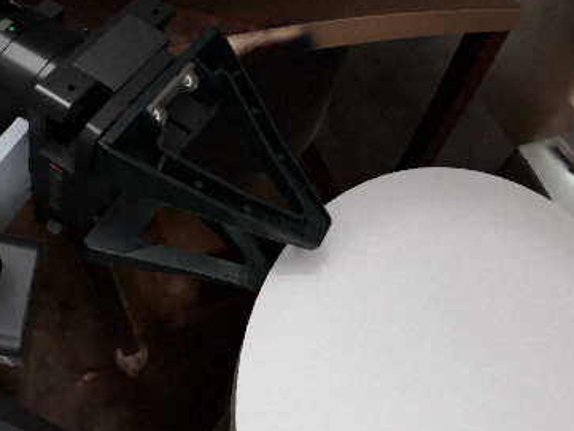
The surface at (x=291, y=310) lies at roughly 18 cm from the camera.
The surface at (x=232, y=142) lies at roughly 63 cm from the camera.
The surface at (x=315, y=427) lies at roughly 16 cm from the camera.
The surface at (x=412, y=126) lies at roughly 113 cm from the camera.
The surface at (x=560, y=352) lies at roughly 19 cm from the camera.
The surface at (x=123, y=142) lies at roughly 15 cm from the camera.
The surface at (x=29, y=85) has a depth from the camera of 16 cm.
Taking depth into account, the surface at (x=560, y=352) and the surface at (x=232, y=142) are 49 cm apart.
